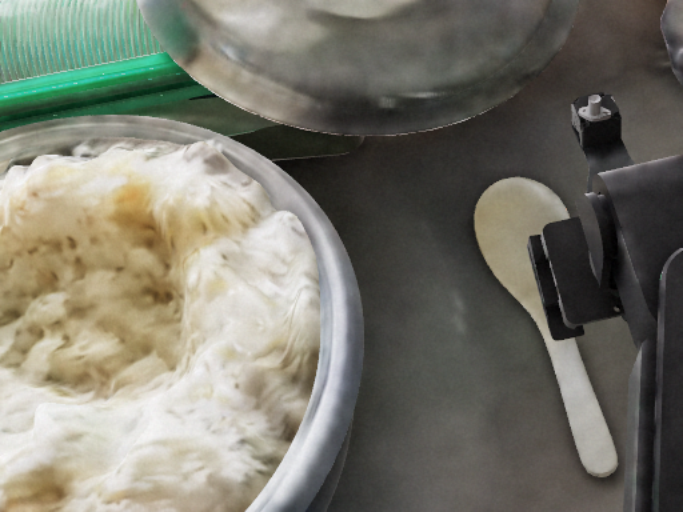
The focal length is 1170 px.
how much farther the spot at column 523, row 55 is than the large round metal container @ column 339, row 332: 144 mm
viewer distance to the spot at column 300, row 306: 764 mm
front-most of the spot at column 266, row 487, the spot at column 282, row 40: the spot at column 266, row 487
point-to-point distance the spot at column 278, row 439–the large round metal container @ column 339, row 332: 78 mm
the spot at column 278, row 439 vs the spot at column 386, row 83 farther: the spot at column 386, row 83
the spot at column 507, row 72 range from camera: 883 mm
